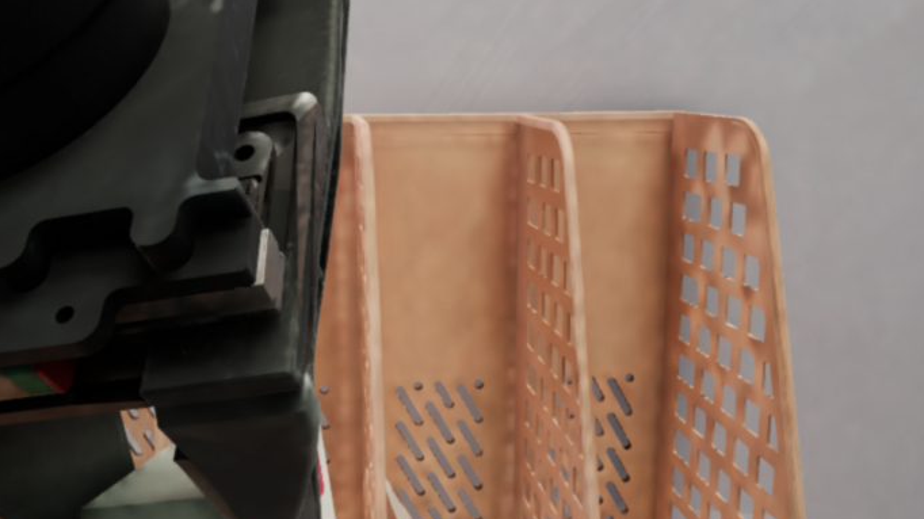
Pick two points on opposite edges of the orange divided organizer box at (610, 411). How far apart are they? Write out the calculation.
True size ~ 22.3 cm
Edges: (324, 415), (795, 410)
Size in pixels = sqrt((795 - 324)**2 + (415 - 410)**2) = 471 px
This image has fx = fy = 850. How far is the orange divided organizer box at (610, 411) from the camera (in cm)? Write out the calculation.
Depth = focal length * true size / size in pixels = 850 * 22.3 / 471 = 40.2 cm
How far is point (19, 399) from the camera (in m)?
0.11
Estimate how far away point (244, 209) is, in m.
0.10
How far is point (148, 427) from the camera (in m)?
0.44
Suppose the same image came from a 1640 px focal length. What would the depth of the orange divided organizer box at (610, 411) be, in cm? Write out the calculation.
Depth = focal length * true size / size in pixels = 1640 * 22.3 / 471 = 77.6 cm
